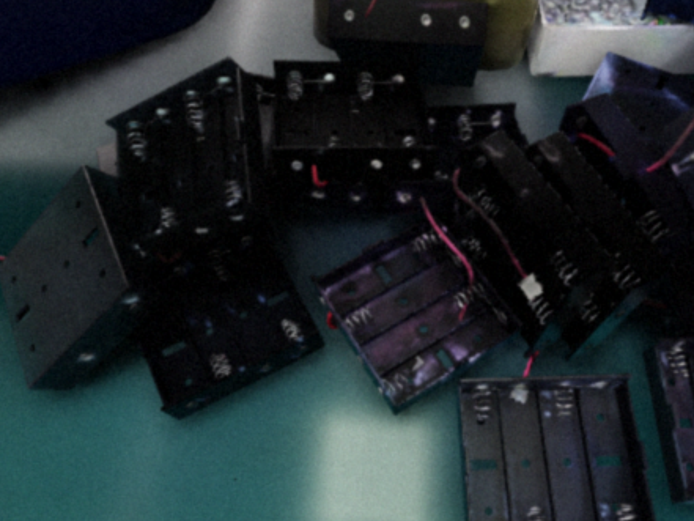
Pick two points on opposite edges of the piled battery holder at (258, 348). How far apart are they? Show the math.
True span: about 6.5 cm
Edge pixels: (141, 356), (292, 280)
Span in the image = sqrt((292 - 141)^2 + (356 - 280)^2) = 169 px
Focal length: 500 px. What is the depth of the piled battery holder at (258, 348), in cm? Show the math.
Distance from the camera = focal length * true span / span in the image = 500 * 6.5 / 169 = 19.2 cm
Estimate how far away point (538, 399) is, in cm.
19.0
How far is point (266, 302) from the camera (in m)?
0.210
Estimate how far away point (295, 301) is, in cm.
21.0
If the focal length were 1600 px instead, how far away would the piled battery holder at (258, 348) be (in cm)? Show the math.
Distance from the camera = focal length * true span / span in the image = 1600 * 6.5 / 169 = 61.5 cm
